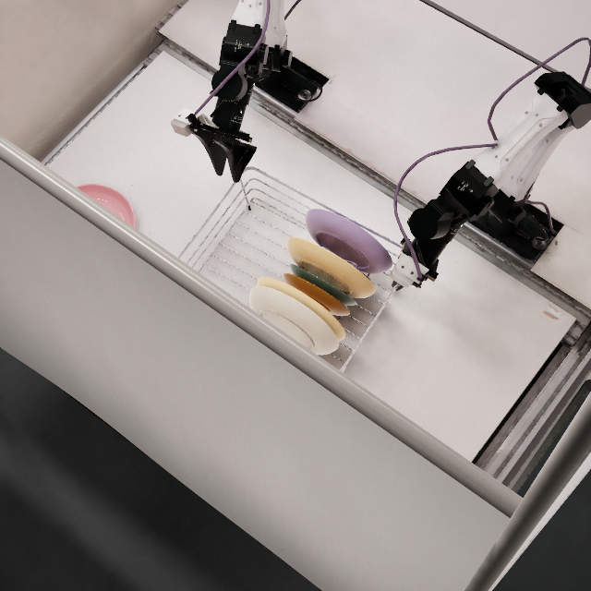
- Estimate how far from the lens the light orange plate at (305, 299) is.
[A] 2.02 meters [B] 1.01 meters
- A
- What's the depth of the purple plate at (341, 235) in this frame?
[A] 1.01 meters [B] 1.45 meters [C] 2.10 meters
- C
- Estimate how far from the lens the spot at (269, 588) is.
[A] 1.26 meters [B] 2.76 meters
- B
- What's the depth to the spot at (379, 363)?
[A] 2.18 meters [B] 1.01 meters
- A
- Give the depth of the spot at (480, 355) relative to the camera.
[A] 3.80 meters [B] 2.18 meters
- B
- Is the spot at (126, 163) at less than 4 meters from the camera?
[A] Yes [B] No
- A
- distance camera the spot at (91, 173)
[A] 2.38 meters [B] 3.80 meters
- A
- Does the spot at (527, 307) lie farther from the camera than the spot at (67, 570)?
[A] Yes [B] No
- B
